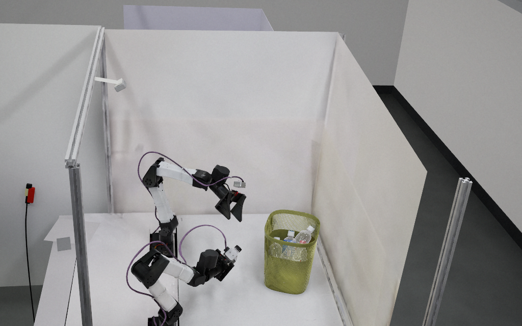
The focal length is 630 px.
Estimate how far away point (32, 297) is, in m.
3.851
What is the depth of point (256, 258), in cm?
309.3
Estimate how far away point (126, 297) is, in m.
2.779
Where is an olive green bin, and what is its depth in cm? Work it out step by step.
Pixel: (285, 271)
Opposite edges: (279, 291), (295, 210)
Apparent size = sqrt((295 - 279)**2 + (291 - 210)**2) = 83 px
Actual size ~ 37.5 cm
Distance = focal length * actual size / apparent size = 630 * 37.5 / 83 = 284.6 cm
